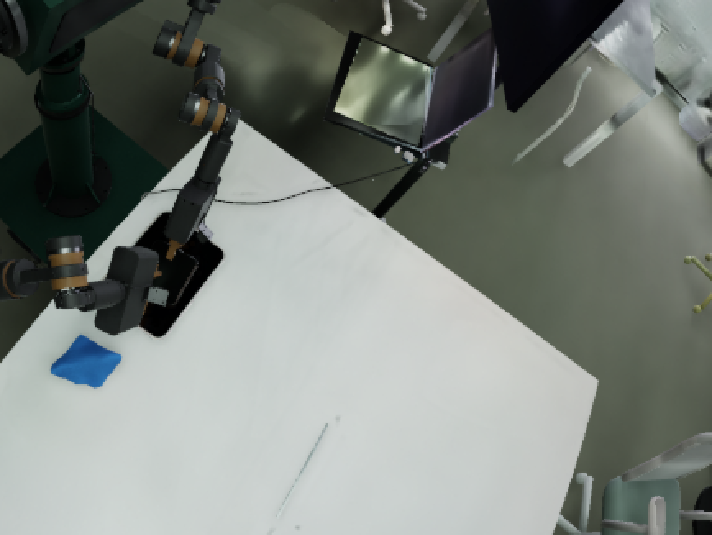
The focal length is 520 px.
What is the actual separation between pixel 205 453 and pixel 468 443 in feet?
1.843

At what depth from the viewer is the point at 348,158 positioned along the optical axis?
7.242 ft

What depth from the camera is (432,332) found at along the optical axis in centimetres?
115.7

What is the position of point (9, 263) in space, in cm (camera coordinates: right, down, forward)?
(-51.0, 0.5, 64.2)

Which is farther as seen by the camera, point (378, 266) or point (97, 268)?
point (378, 266)

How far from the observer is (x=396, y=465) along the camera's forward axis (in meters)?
1.005

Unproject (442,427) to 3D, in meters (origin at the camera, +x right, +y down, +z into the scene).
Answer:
(0.187, 0.348, 1.077)

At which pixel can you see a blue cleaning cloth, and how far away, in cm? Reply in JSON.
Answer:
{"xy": [91, 358], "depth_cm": 82.1}

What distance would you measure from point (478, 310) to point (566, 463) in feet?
1.510

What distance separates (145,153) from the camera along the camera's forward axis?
1558 mm

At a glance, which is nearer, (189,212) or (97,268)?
(189,212)

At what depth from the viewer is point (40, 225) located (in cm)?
133.2

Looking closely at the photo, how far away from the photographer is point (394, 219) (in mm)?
2180

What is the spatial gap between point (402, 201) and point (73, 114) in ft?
4.824

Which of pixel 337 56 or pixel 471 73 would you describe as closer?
pixel 471 73

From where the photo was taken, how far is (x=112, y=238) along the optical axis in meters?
0.944

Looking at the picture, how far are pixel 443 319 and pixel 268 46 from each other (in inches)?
67.77

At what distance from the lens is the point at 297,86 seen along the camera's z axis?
225.5 centimetres
